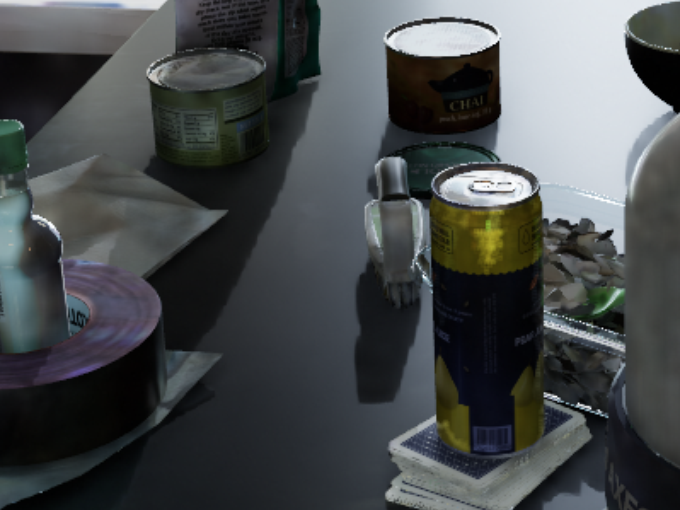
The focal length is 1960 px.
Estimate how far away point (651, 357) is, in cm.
57.3
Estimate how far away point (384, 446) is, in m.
1.05
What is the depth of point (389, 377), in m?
1.12
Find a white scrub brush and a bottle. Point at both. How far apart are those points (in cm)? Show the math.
White scrub brush: at (387, 232), depth ≈ 117.7 cm
Bottle: at (28, 294), depth ≈ 106.2 cm
Gap across the image ≈ 19.6 cm
Depth gap = 117.7 − 106.2 = 11.5 cm
Total distance = √(gap across the image² + depth gap²) = √(19.6² + 11.5²) = 22.7 cm
